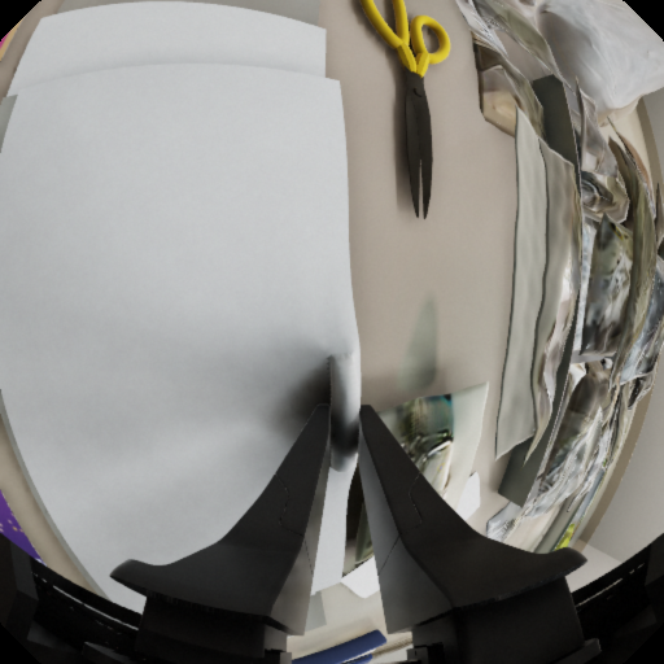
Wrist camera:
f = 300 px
Between the yellow handled scissors at pixel (413, 99) and the crumpled plastic packet at pixel (602, 161), the more distant from the lens is the crumpled plastic packet.
Point (642, 336) appears at a camera distance of 18.2 centimetres.
Between point (121, 292) and point (592, 335), the greater distance from the camera belongs to point (592, 335).
The photo places point (541, 383) at a depth of 17.2 centimetres.
The segment joining the crumpled plastic packet at pixel (602, 161) and the yellow handled scissors at pixel (413, 99) has a length of 20.0 centimetres.
Between point (592, 335) and point (541, 383), the distance is 8.0 centimetres.
The distance from point (121, 292) to point (637, 195) is 33.1 centimetres.
